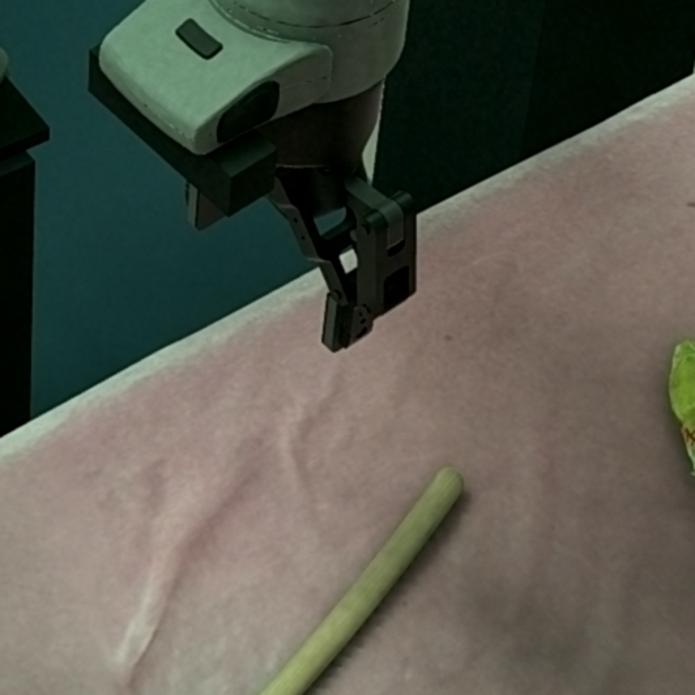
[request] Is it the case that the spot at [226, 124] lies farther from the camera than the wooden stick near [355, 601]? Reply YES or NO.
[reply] NO
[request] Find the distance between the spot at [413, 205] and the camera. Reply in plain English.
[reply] 1.57 metres or so.
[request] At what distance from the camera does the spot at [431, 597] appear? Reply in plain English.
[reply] 1.85 metres.
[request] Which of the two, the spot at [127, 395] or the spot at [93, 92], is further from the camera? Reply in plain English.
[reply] The spot at [127, 395] lies farther out.
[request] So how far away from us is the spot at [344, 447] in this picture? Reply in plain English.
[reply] About 1.91 metres.
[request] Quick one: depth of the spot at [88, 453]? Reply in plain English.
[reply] It's roughly 1.89 metres from the lens.
